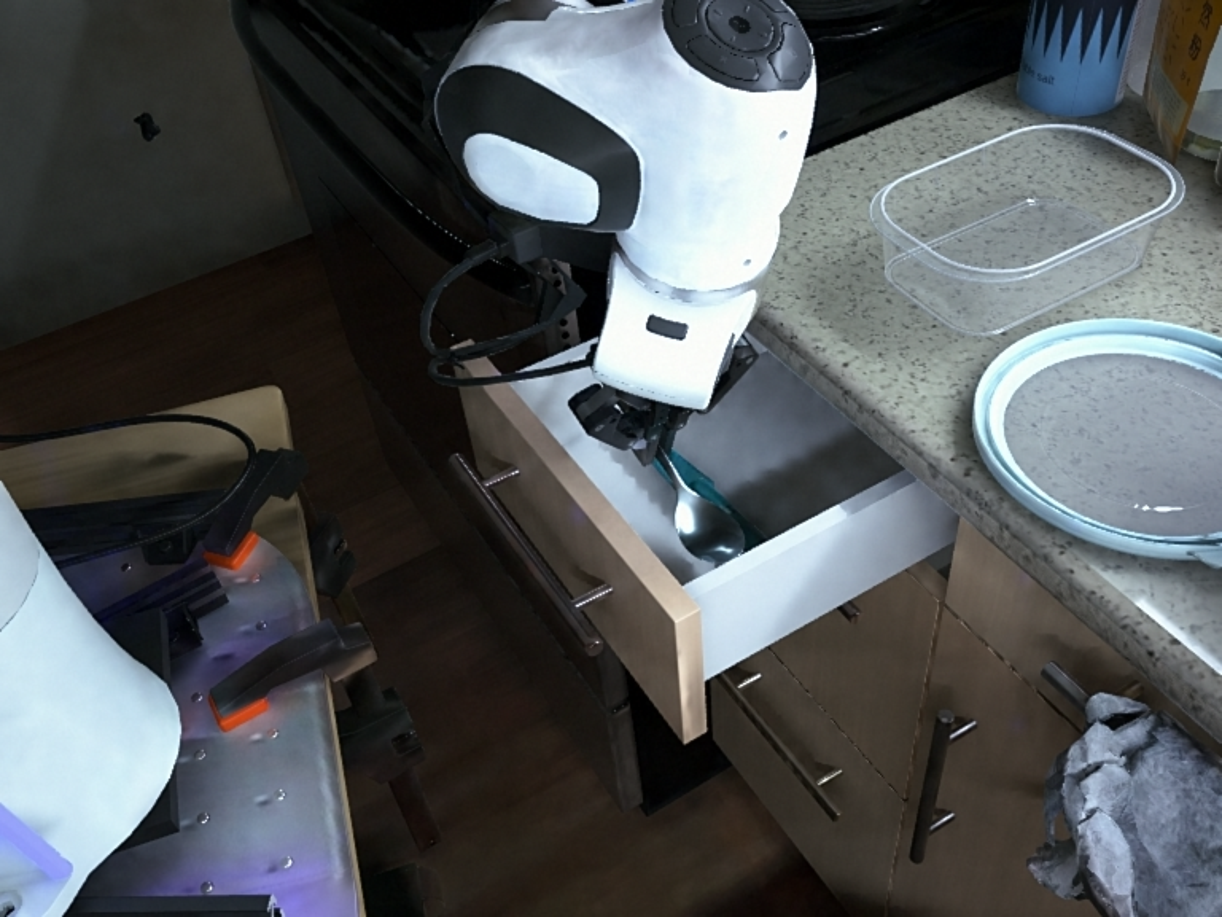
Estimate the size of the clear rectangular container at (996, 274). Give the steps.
Physical size ≈ 20.0 cm
Opposite edges: (886, 281), (1171, 164)
Size in pixels = √((1171 − 886)² + (281 − 164)²) = 308 px
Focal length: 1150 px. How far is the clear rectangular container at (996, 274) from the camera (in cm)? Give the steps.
Distance from the camera = focal length × physical size / size in pixels = 1150 × 20.0 / 308 = 74.7 cm
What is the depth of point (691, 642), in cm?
67.0
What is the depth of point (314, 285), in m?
2.37
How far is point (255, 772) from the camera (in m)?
0.62
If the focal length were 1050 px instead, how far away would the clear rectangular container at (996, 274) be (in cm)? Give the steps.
Distance from the camera = focal length × physical size / size in pixels = 1050 × 20.0 / 308 = 68.2 cm
